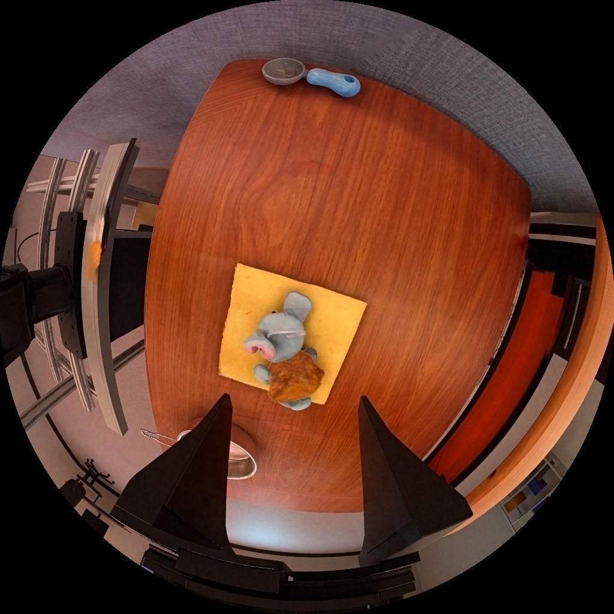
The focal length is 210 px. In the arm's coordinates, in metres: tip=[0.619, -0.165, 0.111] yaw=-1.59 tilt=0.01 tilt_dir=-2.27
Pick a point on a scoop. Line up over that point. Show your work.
Scoop: at (276, 75)
Where the gripper would land: (296, 373)
Error right in the picture ≈ -0.021 m
Error up in the picture ≈ 0.250 m
Picture right, in the arm's axes = (cos(yaw), sin(yaw)) = (cos(-1.59), sin(-1.59)) = (-0.019, -1.000)
Picture up, in the arm's axes = (-sin(yaw), cos(yaw)) = (1.000, -0.019)
Move = error right × picture right + error up × picture up = -0.021 × (-0.019, -1.000) + 0.250 × (1.000, -0.019) = (0.250, 0.016) m
Target = tip + move = (0.619, -0.165) + (0.250, 0.016) = (0.869, -0.149) m
Distance to move = √(0.250² + 0.016²) = 0.251 m
Lined up to begin with (within 0.02 m)? 0.251 ≥ 0.02, so no
